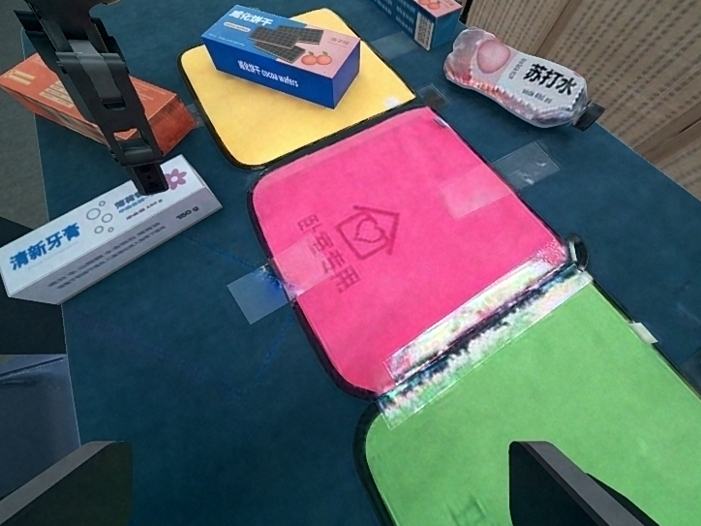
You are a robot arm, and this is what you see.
Which is nearer to us in this shot, the pink mat seen at 372,258 or the point at 117,25? Answer: The pink mat seen at 372,258
Give me the depth of the yellow mat seen at 267,125. Answer: 0.335 meters
How much is the distance from the pink mat seen at 372,258 to the long white box seen at 32,273? Answer: 0.321 meters
What's the distance from my viewpoint to the long white box seen at 32,273? Answer: 0.220 meters
So how far away from us is the clear drink bottle seen at 562,97 in this picture? Answer: 0.287 meters
Calculate the distance from the yellow mat seen at 267,125 to the clear drink bottle seen at 562,97. Answer: 0.380 meters
From the camera's point of view, is the point at 273,399 or the point at 485,153 farther away? Answer: The point at 485,153
the point at 80,223 or the point at 318,79 nearer to camera Answer: The point at 80,223
